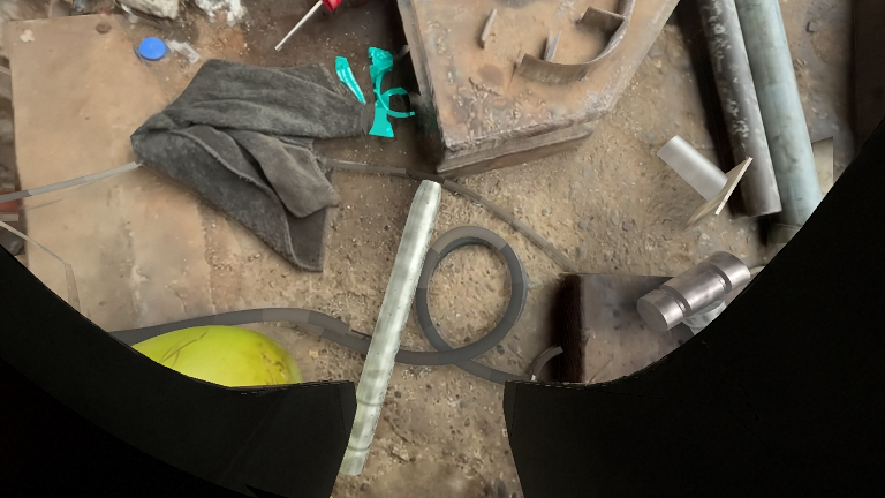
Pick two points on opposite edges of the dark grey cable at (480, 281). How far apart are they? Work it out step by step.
Actual size ~ 16.7 cm
Endpoints: (462, 369), (491, 230)
Size in pixels = sqrt((491 - 462)**2 + (369 - 230)**2) = 142 px
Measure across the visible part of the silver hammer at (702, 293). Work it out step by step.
Actual size ~ 10.0 cm
Endpoints: (651, 326), (746, 266)
Size in pixels = sqrt((746 - 651)**2 + (326 - 266)**2) = 112 px
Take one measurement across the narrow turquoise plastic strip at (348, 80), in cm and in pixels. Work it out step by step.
Actual size ~ 6.3 cm
Endpoints: (336, 56), (359, 102)
Size in pixels = sqrt((359 - 336)**2 + (102 - 56)**2) = 51 px
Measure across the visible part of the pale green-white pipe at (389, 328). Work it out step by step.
Actual size ~ 33.7 cm
Endpoints: (347, 474), (432, 181)
Size in pixels = sqrt((432 - 347)**2 + (474 - 181)**2) = 305 px
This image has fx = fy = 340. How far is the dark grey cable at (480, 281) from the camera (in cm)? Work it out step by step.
Distance from the camera = focal length * actual size / size in pixels = 340 * 16.7 / 142 = 40.0 cm
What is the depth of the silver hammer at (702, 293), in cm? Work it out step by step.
Distance from the camera = focal length * actual size / size in pixels = 340 * 10.0 / 112 = 30.4 cm
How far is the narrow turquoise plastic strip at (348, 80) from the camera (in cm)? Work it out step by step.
Distance from the camera = focal length * actual size / size in pixels = 340 * 6.3 / 51 = 42.0 cm
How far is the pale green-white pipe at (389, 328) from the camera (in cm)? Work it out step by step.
Distance from the camera = focal length * actual size / size in pixels = 340 * 33.7 / 305 = 37.6 cm
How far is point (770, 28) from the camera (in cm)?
38.8
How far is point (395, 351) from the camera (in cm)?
38.3
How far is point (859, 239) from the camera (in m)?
0.02
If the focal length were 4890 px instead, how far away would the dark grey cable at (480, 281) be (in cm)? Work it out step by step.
Distance from the camera = focal length * actual size / size in pixels = 4890 * 16.7 / 142 = 575.1 cm
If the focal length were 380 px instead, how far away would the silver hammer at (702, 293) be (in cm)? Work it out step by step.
Distance from the camera = focal length * actual size / size in pixels = 380 * 10.0 / 112 = 33.9 cm
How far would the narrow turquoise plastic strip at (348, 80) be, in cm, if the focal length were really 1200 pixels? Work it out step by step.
Distance from the camera = focal length * actual size / size in pixels = 1200 * 6.3 / 51 = 148.2 cm
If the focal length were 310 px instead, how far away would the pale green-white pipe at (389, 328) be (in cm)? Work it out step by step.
Distance from the camera = focal length * actual size / size in pixels = 310 * 33.7 / 305 = 34.3 cm
